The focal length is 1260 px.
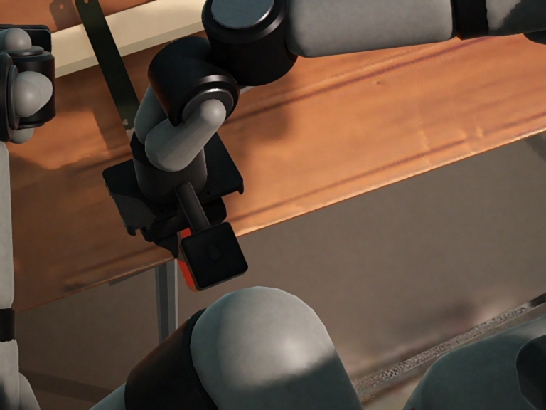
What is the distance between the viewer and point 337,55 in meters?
1.202

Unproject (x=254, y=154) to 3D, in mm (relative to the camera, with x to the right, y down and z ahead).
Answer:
(-17, -46, 1162)

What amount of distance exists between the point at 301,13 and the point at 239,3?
0.046m

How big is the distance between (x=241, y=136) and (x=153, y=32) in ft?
0.413

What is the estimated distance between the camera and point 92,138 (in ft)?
3.774

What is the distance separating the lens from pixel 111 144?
1151mm

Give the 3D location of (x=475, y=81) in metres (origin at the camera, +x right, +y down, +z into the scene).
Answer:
(0.194, -0.119, 1.209)

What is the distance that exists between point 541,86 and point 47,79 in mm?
512

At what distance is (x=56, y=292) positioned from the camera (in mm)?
1104

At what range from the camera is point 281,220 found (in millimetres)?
1146

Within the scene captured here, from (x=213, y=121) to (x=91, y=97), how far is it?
0.880 feet

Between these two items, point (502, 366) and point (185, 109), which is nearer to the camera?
point (502, 366)

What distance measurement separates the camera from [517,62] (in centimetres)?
122.0

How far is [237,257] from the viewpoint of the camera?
96.8 cm

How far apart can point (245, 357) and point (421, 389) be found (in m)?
0.108

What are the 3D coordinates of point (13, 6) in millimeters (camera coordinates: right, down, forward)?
(-243, -186, 1181)

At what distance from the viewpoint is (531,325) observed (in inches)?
28.13

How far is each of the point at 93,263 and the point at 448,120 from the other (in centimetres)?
35.9

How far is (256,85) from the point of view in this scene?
940 mm

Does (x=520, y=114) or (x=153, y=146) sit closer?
(x=153, y=146)

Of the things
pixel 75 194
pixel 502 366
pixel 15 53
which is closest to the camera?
pixel 502 366

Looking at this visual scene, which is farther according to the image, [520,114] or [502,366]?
[520,114]

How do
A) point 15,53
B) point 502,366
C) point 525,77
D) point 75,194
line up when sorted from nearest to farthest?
point 502,366 → point 15,53 → point 75,194 → point 525,77
